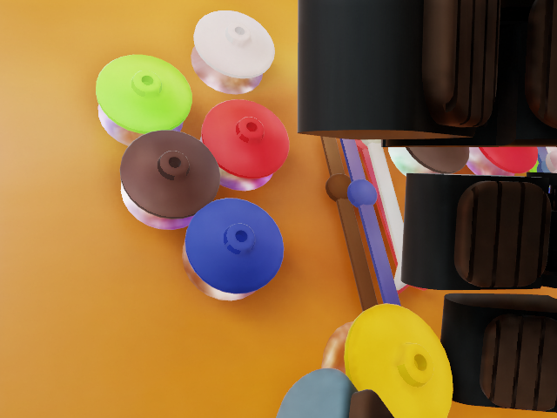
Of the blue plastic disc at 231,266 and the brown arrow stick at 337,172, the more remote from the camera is the brown arrow stick.
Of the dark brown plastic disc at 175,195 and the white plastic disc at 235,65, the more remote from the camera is the white plastic disc.
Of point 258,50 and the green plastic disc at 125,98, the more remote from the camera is point 258,50.
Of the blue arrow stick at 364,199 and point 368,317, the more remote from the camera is the blue arrow stick at 364,199.
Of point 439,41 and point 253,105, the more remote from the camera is point 253,105.
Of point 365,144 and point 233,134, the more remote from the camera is point 365,144.
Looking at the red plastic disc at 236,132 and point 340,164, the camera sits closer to the red plastic disc at 236,132.
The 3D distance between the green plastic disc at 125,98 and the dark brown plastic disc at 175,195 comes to 29 millimeters.
